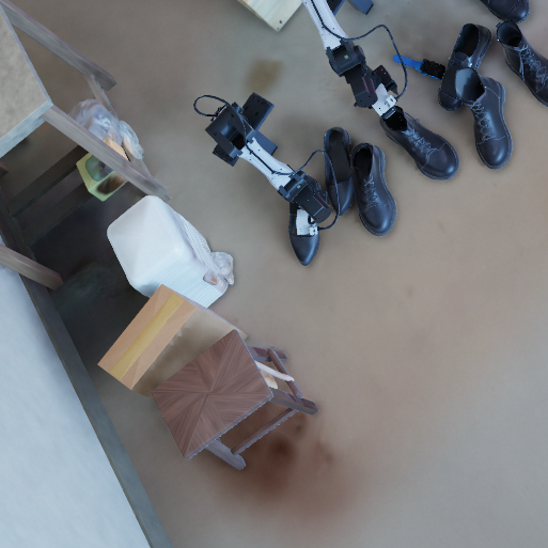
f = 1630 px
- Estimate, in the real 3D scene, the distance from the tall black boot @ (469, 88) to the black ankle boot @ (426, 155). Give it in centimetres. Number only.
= 22
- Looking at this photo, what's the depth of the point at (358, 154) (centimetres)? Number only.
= 460
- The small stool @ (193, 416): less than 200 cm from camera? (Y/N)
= N
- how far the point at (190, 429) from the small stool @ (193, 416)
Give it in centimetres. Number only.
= 4
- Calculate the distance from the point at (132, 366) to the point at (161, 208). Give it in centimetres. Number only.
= 45
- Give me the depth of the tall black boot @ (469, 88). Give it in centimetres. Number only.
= 442
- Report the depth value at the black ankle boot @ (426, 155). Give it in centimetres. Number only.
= 446
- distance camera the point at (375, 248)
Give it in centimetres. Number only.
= 452
